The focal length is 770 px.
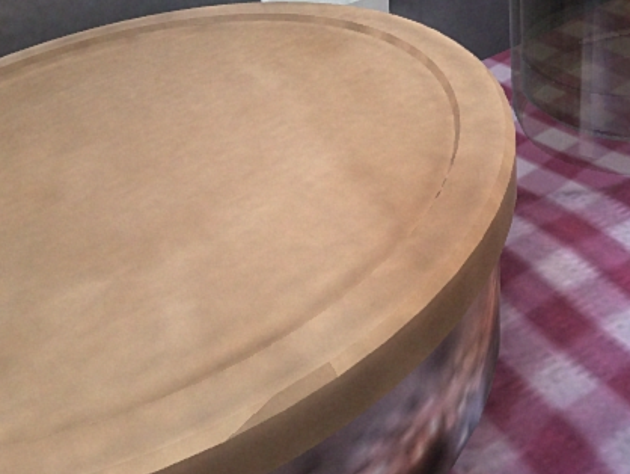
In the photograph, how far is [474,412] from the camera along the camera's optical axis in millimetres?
133

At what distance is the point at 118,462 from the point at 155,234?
47 mm

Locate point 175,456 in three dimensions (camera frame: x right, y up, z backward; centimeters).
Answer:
(-1.6, -2.5, -8.5)

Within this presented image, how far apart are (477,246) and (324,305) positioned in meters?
0.023

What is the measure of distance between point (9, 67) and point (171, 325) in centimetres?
12.3

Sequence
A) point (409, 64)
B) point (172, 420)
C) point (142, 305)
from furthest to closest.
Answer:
point (409, 64) > point (142, 305) > point (172, 420)

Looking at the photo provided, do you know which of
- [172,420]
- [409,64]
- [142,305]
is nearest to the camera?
[172,420]

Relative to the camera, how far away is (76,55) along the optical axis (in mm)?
200

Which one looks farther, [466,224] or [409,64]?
[409,64]

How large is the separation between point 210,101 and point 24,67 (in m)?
0.066

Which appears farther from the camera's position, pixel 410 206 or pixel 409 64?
pixel 409 64

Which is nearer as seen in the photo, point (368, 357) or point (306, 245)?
point (368, 357)

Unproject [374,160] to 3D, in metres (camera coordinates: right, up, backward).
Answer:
(0.010, 0.013, -0.130)

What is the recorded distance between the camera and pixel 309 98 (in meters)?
0.154

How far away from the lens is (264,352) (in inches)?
3.73

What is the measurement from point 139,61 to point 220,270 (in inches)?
3.69

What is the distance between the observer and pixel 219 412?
88mm

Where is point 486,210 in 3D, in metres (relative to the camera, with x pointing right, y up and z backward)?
(0.025, 0.004, -0.110)

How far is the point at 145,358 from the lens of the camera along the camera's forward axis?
10.1 cm

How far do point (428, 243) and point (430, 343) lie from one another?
0.014m

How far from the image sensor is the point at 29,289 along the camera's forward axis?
0.119 m

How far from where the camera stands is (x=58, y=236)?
0.130 m

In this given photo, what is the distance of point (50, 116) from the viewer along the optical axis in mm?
171
